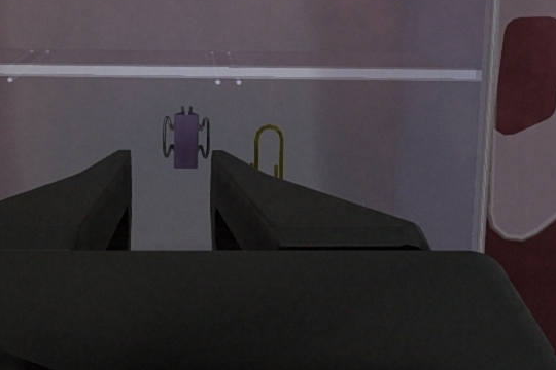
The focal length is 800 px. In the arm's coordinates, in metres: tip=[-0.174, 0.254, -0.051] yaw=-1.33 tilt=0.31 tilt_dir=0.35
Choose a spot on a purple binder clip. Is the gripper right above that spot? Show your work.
Purple binder clip: pixel (189, 134)
Going straight down, the gripper lands at: (173, 154)
Offset right in the picture ≈ 0.004 m
Offset up in the picture ≈ 0.006 m
Picture right, in the arm's axes = (cos(yaw), sin(yaw)) = (cos(-1.33), sin(-1.33)) = (0.238, -0.971)
Picture up, in the arm's axes = (-sin(yaw), cos(yaw)) = (0.971, 0.238)
Move = offset right × picture right + offset up × picture up = 0.004 × (0.238, -0.971) + 0.006 × (0.971, 0.238) = (0.007, -0.002) m
Goal = tip + move = (-0.174, 0.254) + (0.007, -0.002) = (-0.167, 0.252) m
Length of the move = √(0.007² + (-0.002)²) = 0.007 m
Lined up (within 0.02 m)? 0.007 < 0.02, so yes
